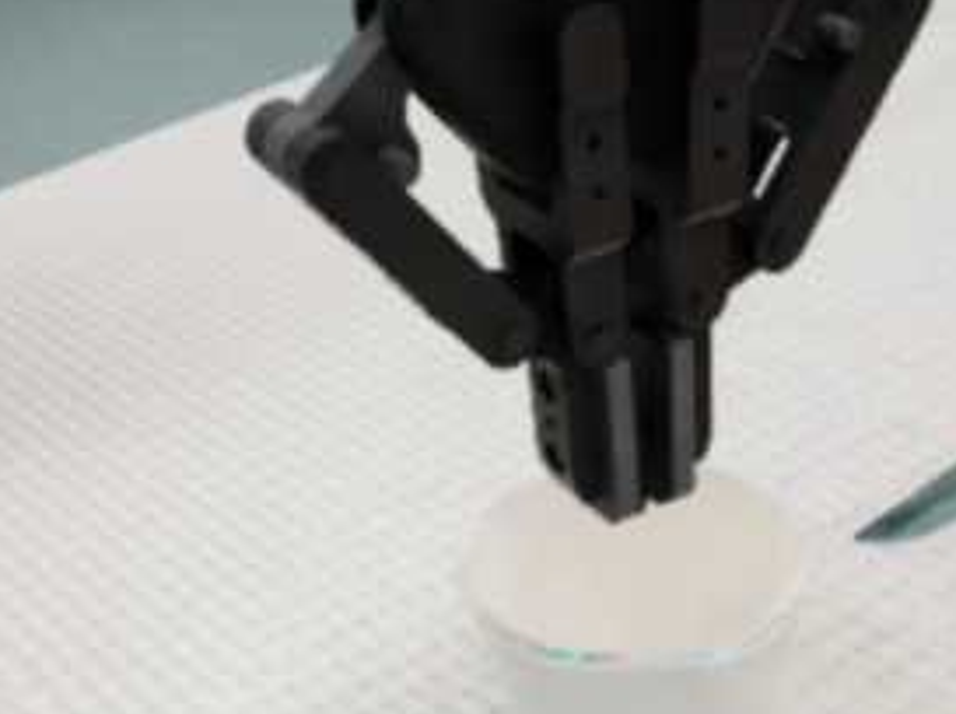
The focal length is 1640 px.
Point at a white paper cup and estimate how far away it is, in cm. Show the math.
Pixel: (621, 701)
Opposite edges: (487, 644), (783, 702)
Size in the image = sqrt((783 - 487)**2 + (702 - 644)**2) = 302 px
True size ~ 6.3 cm
Depth = focal length * true size / size in the image = 1640 * 6.3 / 302 = 34.2 cm
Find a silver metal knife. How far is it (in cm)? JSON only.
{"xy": [950, 498], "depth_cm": 47.5}
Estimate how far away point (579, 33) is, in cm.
25.7
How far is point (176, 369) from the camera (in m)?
0.604
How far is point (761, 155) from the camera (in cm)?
31.9
